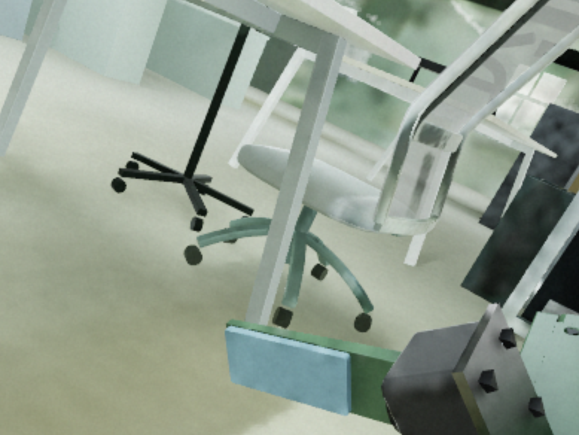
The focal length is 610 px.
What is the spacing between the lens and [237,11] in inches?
52.48

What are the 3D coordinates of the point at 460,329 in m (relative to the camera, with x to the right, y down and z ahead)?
(0.034, 0.023, 0.128)

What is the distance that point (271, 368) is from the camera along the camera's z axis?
8.12 inches

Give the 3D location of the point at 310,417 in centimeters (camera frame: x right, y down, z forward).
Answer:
(4.5, 43.2, 129.4)

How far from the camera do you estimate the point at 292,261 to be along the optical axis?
5.780ft

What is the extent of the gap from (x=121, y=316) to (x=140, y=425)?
14.87 inches

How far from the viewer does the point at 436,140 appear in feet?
5.122

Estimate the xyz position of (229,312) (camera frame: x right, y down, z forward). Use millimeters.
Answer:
(-162, 257, 1626)

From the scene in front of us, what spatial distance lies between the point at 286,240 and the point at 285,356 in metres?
1.285

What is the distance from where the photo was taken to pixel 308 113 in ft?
4.712

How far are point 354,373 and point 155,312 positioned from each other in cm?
129.9

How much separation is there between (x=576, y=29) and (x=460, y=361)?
1771 millimetres

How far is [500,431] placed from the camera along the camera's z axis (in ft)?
0.372

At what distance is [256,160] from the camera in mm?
1617

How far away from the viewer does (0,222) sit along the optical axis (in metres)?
1.517

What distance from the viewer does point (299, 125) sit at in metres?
1.446

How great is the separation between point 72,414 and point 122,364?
8.44 inches
